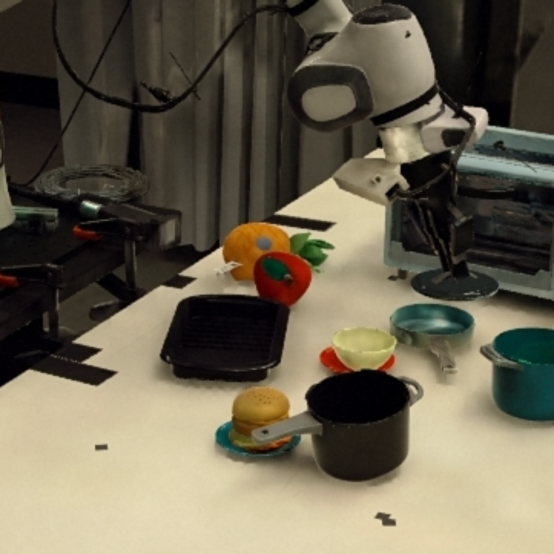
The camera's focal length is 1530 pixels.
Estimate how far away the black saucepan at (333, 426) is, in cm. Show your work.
Real size: about 12.2 cm
Edge pixels: (322, 470), (349, 371)
Size in pixels = sqrt((349 - 322)^2 + (470 - 371)^2) = 103 px
Depth = focal length * real size / size in pixels = 1530 * 12.2 / 103 = 181.2 cm
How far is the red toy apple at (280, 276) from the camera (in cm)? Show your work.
Real size: about 8.3 cm
Edge pixels: (254, 267), (309, 286)
Size in pixels = sqrt((309 - 254)^2 + (286 - 267)^2) = 58 px
Depth = focal length * real size / size in pixels = 1530 * 8.3 / 58 = 218.9 cm
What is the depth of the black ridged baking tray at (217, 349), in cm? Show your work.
Real size: about 15.2 cm
Edge pixels: (167, 333), (283, 341)
Size in pixels = sqrt((283 - 167)^2 + (341 - 333)^2) = 116 px
Depth = focal length * real size / size in pixels = 1530 * 15.2 / 116 = 200.5 cm
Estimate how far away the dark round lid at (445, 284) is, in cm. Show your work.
Real size: about 11.2 cm
Edge pixels: (411, 284), (498, 284)
Size in pixels = 498 - 411 = 87 px
Depth = focal length * real size / size in pixels = 1530 * 11.2 / 87 = 197.0 cm
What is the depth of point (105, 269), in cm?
217.6
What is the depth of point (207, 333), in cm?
207.3
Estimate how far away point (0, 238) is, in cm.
221.6
